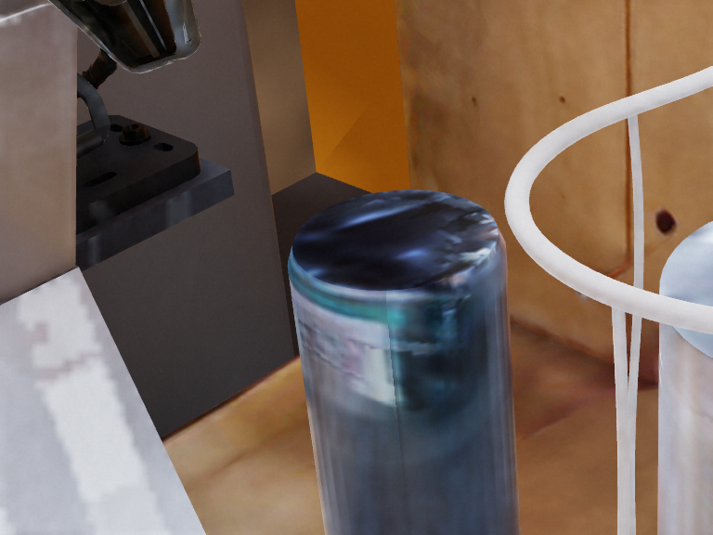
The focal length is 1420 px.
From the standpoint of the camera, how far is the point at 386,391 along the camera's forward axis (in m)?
0.281

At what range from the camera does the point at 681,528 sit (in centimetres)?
24.0

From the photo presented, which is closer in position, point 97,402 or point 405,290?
point 405,290

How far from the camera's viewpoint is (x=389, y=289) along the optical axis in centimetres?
27.1

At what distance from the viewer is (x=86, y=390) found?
34.8cm

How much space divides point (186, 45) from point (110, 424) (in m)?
0.145

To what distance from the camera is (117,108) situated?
2155mm

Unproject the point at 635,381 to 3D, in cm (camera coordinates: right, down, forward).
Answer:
(5.6, 2.3, 28.4)

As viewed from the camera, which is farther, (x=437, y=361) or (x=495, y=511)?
(x=495, y=511)

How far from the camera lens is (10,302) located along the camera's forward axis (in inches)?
13.41

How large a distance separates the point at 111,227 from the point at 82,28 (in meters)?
0.334

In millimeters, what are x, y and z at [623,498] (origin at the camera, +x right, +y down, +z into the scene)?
(40, 35, 215)

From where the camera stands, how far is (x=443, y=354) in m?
0.278

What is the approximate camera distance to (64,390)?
0.345 m

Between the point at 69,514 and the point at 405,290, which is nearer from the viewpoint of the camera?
the point at 405,290

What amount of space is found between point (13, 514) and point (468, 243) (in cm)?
13.1
